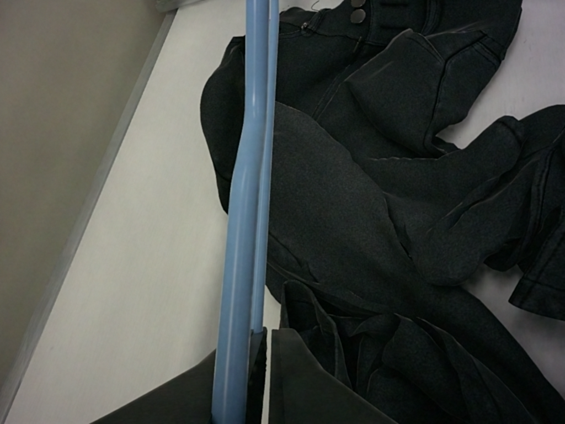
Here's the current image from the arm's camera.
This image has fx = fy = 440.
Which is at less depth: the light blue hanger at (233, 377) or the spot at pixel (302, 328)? the light blue hanger at (233, 377)
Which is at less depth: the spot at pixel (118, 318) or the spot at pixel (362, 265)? the spot at pixel (362, 265)
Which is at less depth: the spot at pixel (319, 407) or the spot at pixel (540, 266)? the spot at pixel (319, 407)
